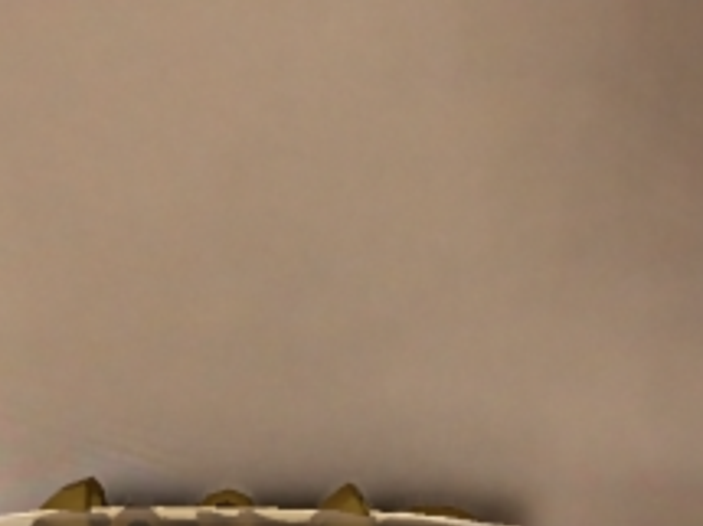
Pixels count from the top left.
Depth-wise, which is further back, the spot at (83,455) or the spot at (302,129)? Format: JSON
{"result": "spot at (83,455)"}

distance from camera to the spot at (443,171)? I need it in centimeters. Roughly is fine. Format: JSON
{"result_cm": 8}

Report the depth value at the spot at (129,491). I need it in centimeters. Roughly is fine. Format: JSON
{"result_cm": 10}

